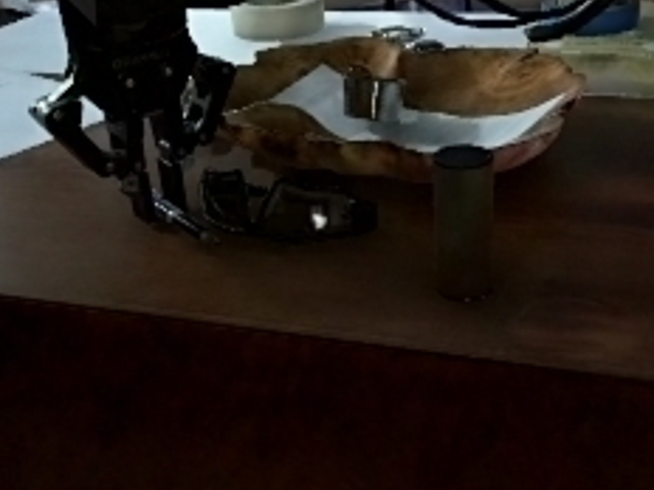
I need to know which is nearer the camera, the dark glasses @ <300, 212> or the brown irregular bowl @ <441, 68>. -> The dark glasses.
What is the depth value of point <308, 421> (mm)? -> 461 millimetres.
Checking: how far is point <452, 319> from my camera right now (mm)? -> 431 millimetres.
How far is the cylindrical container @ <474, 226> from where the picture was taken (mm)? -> 420 millimetres.
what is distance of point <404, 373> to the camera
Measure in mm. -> 421 millimetres.
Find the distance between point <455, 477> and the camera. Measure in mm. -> 445 millimetres.
